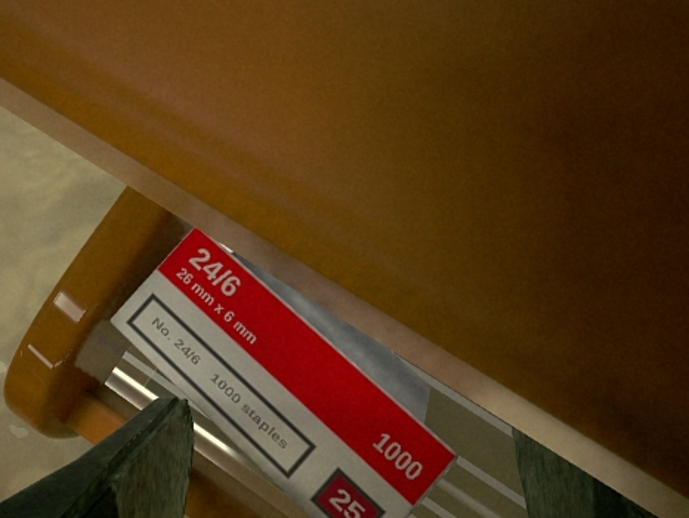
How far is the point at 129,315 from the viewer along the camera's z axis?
0.157m

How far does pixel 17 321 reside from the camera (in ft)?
0.669

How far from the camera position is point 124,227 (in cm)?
15.9

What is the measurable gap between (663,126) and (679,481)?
0.034ft

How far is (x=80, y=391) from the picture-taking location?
0.539 ft

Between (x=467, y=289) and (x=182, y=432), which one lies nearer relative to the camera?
(x=467, y=289)

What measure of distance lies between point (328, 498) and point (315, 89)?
0.127 m

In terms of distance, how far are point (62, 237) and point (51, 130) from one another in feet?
0.602

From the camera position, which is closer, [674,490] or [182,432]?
[674,490]

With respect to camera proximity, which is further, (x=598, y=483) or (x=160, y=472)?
(x=160, y=472)

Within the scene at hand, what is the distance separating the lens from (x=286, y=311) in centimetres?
15.2

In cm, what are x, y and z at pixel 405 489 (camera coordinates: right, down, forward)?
(1.1, 4.1, 14.1)

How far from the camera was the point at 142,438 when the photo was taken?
128 millimetres

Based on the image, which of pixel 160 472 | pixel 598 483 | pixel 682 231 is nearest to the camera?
pixel 682 231

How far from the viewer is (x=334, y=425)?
0.146 metres

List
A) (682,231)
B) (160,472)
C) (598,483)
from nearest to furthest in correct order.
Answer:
(682,231), (598,483), (160,472)

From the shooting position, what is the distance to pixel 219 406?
150 millimetres

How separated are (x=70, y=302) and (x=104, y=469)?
5.5 cm

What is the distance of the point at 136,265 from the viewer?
158 mm

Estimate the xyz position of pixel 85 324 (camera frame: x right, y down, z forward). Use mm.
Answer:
(-51, 13, 154)

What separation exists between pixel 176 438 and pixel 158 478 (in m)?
0.013

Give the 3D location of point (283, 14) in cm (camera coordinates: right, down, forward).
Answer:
(-0.2, -0.8, 2.6)
